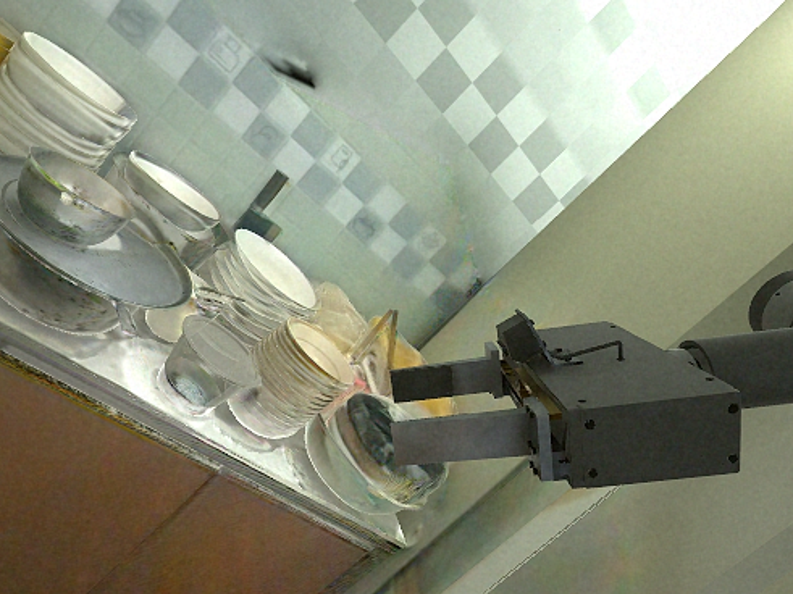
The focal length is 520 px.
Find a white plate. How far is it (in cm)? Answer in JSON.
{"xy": [264, 271], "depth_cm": 115.7}
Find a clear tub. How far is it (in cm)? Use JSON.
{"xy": [202, 381], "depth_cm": 82.8}
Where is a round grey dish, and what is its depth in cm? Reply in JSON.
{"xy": [112, 270], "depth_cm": 77.7}
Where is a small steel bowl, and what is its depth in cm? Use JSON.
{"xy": [99, 223], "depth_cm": 71.1}
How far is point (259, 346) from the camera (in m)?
0.994
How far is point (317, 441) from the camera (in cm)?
102.6
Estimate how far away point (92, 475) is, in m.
0.853
